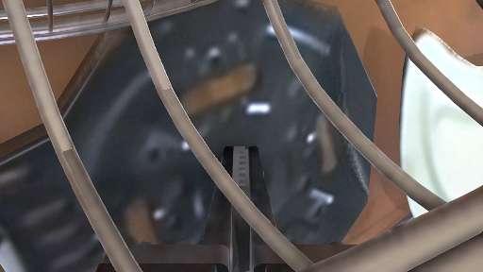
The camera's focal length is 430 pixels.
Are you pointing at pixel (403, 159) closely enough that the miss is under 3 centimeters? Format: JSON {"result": false}
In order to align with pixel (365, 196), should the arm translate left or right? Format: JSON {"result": "right"}
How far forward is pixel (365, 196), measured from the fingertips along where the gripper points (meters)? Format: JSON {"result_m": 0.034}
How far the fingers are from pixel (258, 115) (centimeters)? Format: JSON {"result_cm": 2.3}
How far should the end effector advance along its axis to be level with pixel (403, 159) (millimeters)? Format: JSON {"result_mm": 8}
